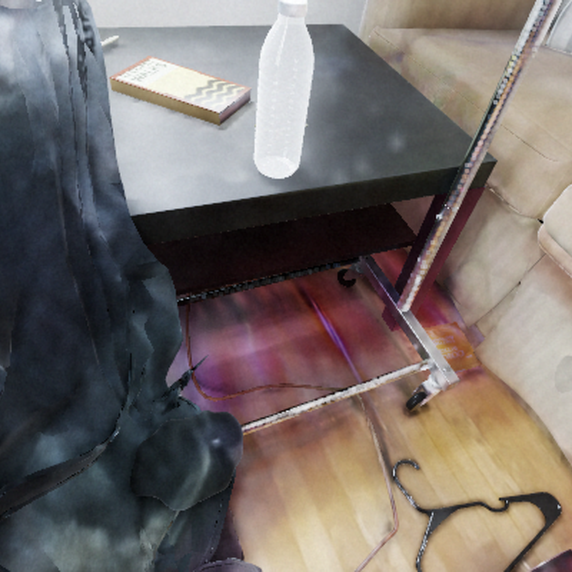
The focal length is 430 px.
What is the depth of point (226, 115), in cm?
64.7
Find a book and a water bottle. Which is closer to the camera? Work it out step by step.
Book: at (159, 73), depth ≈ 67.9 cm
Water bottle: at (279, 140), depth ≈ 52.1 cm
Depths: 52.1 < 67.9
Closer: water bottle
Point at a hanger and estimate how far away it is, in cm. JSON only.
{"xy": [549, 515], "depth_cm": 76.7}
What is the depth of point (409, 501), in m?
0.756
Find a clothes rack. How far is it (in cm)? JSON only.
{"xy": [506, 83], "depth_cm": 53.5}
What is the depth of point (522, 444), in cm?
85.5
